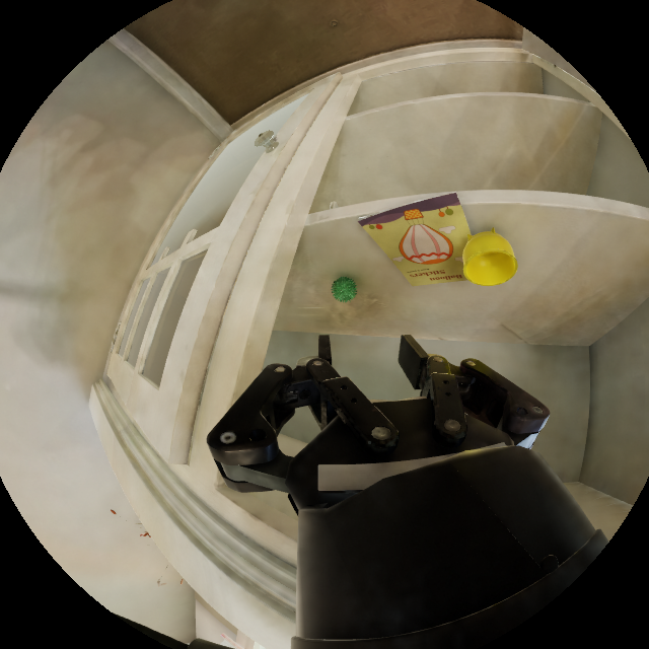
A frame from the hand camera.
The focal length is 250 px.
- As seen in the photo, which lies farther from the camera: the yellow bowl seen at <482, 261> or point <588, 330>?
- point <588, 330>
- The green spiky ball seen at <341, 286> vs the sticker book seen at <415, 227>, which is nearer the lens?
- the sticker book
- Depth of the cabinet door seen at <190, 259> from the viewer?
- 12.6 inches
